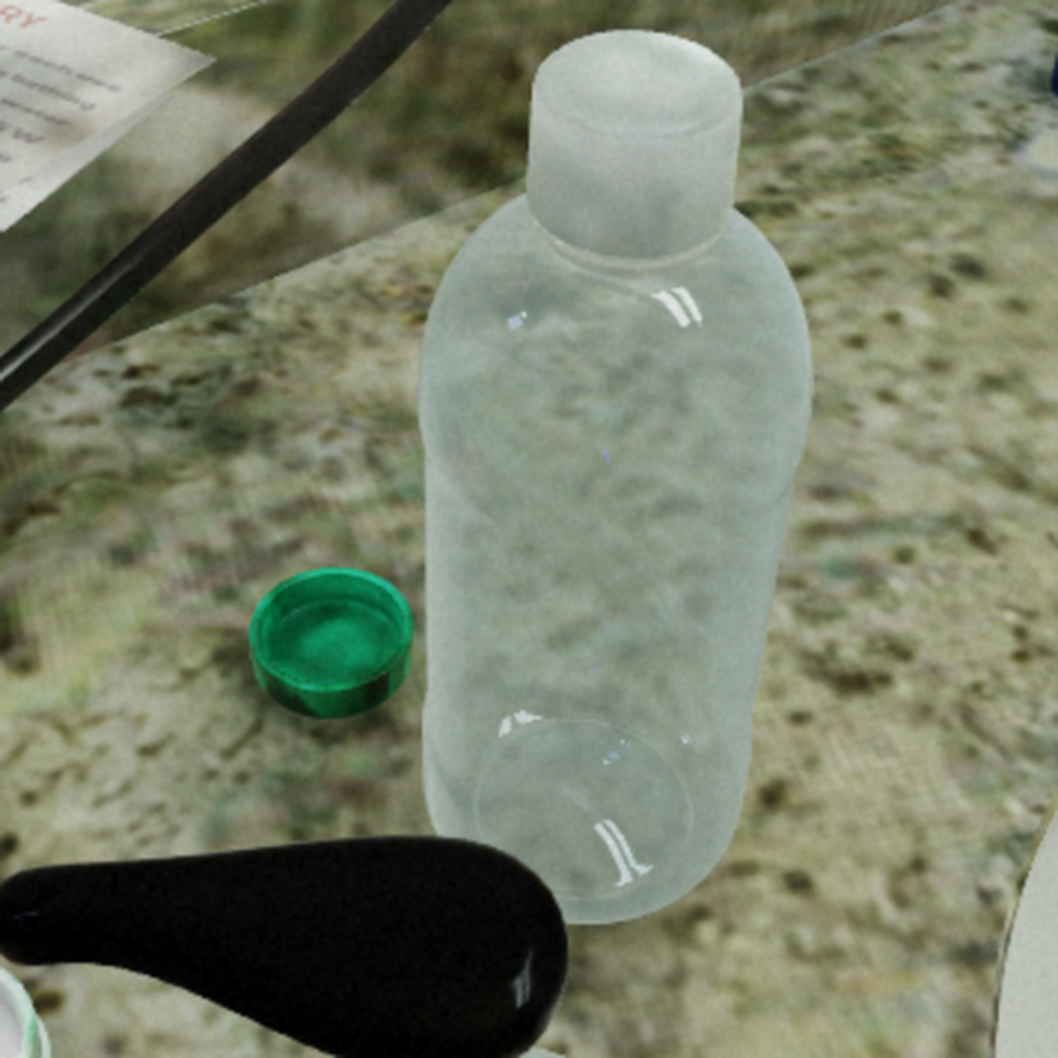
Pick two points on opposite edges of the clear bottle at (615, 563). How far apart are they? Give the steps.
Real span: about 5.5 cm
Endpoints: (425, 550), (778, 575)
Apparent span = sqrt((778 - 425)^2 + (575 - 550)^2) = 354 px
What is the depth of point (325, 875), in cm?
11.4
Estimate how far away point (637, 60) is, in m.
0.238
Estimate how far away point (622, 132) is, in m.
0.225
